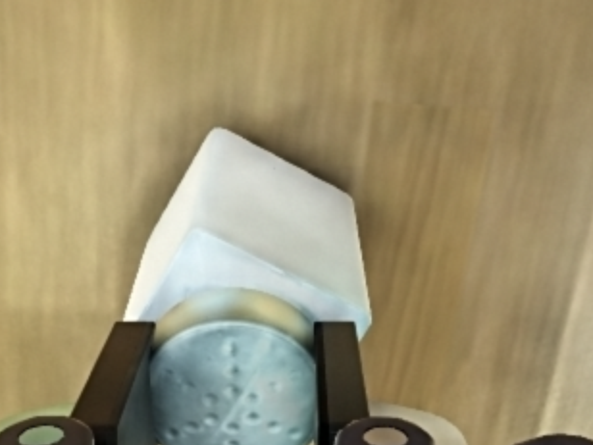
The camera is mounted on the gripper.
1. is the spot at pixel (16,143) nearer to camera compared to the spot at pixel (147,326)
no
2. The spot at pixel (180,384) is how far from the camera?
14.0 centimetres
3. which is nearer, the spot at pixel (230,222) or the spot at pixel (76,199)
the spot at pixel (230,222)
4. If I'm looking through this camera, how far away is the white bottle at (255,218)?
16.1 centimetres
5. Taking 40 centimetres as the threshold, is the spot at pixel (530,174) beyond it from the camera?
no
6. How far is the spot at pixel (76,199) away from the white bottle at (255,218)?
6.0 centimetres
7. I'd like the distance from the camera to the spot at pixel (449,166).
20.1 centimetres
